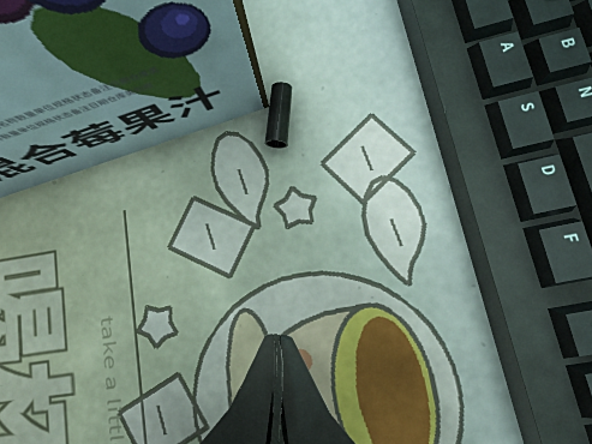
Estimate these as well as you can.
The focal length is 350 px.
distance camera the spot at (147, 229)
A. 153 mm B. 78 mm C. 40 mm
A
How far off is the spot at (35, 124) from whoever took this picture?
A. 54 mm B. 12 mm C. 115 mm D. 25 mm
C
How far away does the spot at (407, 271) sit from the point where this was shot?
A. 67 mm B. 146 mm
B
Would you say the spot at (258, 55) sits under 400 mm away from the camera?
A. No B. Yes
B
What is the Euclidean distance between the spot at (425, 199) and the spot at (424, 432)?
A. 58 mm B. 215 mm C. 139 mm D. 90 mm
D
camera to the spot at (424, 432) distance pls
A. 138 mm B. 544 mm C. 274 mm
A
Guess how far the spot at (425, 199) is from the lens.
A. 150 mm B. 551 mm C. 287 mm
A
